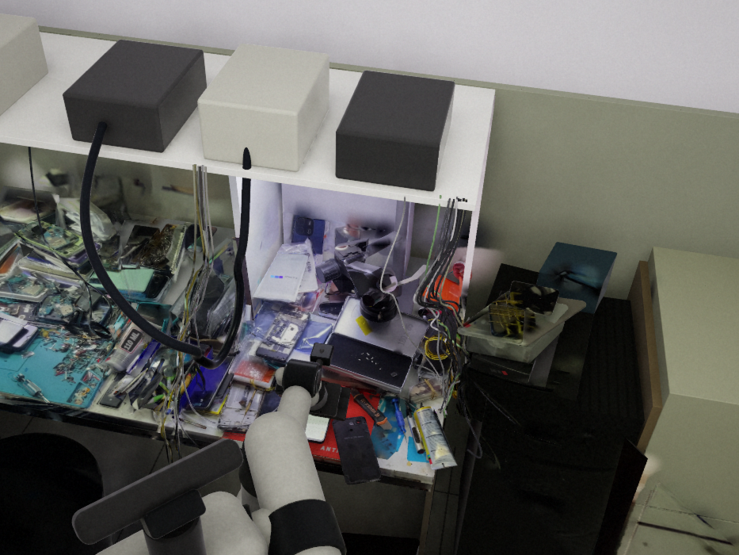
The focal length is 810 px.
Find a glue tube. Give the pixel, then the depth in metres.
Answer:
(121, 357), 1.801 metres

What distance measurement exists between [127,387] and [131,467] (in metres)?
0.907

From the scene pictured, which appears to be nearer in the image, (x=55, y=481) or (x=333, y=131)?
(x=333, y=131)

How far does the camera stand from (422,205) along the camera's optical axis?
206.6 cm

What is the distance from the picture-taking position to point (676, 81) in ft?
5.759

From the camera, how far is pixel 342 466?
5.391ft

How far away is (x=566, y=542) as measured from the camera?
2.025m

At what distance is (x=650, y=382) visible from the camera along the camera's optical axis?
5.662 feet

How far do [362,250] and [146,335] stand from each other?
530 mm

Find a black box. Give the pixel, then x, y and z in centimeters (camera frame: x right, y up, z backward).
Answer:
[159,105], at (-39.3, 32.2, -151.2)

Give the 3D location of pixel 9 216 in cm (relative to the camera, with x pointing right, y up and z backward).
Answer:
(-92.8, 15.8, -208.9)

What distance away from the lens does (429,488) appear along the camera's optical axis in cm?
167.8

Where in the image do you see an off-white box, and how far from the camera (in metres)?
[253,87], 1.515 metres

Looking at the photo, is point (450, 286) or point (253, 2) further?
point (450, 286)

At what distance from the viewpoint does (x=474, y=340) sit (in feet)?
5.491

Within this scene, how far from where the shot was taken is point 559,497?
6.280 feet

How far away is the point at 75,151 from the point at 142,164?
58.0 cm

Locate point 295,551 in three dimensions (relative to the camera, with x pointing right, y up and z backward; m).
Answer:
(-0.087, -0.319, -0.948)

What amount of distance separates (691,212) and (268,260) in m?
1.032

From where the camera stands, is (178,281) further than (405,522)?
No
